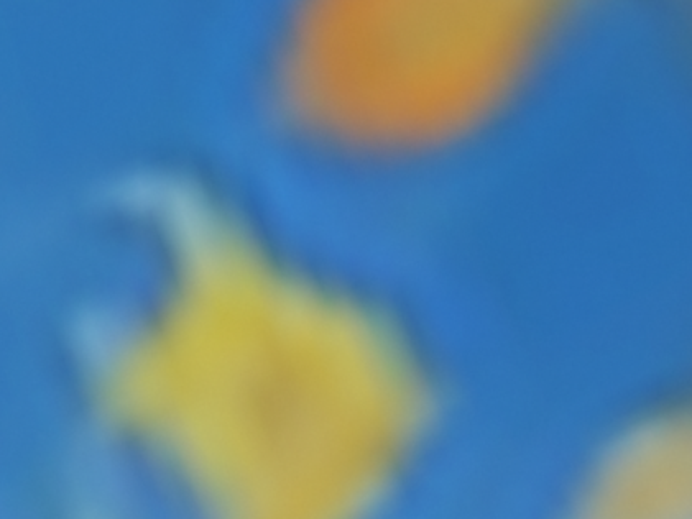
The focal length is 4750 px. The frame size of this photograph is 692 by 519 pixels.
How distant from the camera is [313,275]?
407mm

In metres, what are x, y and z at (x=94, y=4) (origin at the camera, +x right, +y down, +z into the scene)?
(-0.023, -0.023, 0.427)

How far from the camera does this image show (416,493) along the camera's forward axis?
39.4 centimetres

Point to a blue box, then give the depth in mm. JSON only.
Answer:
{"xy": [378, 367], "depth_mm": 402}

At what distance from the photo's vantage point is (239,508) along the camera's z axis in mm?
395

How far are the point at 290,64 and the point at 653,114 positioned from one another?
0.033m

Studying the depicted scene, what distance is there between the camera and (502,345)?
0.402m

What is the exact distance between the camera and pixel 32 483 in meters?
0.399

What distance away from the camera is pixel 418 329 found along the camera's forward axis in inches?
15.88

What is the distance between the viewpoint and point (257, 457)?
398 mm

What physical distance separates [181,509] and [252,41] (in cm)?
4.9

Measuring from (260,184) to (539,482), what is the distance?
0.040 m

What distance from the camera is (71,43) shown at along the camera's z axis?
42.5 cm

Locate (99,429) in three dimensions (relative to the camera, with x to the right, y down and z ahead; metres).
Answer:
(-0.021, 0.014, 0.401)
